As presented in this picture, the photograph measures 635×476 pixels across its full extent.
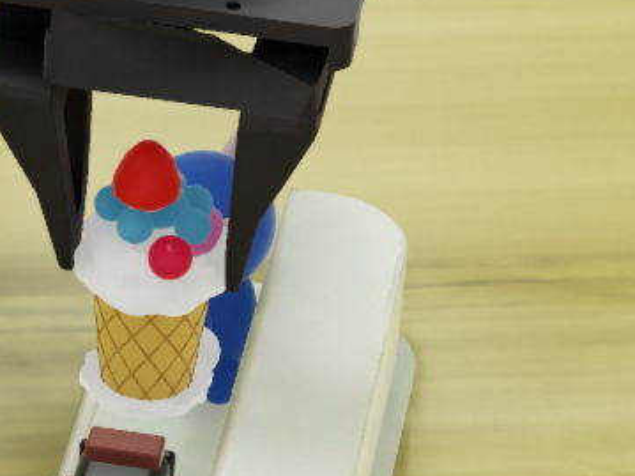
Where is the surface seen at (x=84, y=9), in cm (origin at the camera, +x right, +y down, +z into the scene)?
(-5.9, -5.8, 122.5)

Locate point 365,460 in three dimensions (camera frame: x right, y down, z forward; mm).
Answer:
(13, 62, 1352)

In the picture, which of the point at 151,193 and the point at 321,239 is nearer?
the point at 151,193

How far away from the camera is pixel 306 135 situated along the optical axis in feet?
4.053

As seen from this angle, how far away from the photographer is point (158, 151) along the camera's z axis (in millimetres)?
1278

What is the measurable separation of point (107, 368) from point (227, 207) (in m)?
0.074

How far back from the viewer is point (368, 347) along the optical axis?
4.483 feet

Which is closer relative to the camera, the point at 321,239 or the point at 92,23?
the point at 92,23

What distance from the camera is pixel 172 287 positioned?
50.60 inches

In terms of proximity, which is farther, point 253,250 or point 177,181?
point 253,250

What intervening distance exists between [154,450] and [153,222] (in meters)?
0.063

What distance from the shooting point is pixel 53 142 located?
4.113 feet

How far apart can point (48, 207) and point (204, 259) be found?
44 millimetres

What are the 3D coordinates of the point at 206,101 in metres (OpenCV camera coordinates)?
(-0.028, -0.035, 1.234)

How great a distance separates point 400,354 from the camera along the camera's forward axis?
1439 millimetres

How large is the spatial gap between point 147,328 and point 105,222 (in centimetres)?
3.1

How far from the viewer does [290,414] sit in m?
1.335

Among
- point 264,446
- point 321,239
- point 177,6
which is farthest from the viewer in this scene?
point 321,239

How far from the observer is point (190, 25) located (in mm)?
1223

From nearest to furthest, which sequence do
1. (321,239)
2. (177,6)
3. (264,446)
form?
(177,6), (264,446), (321,239)

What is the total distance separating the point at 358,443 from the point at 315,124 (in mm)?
125

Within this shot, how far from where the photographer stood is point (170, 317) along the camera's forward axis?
129.5 cm
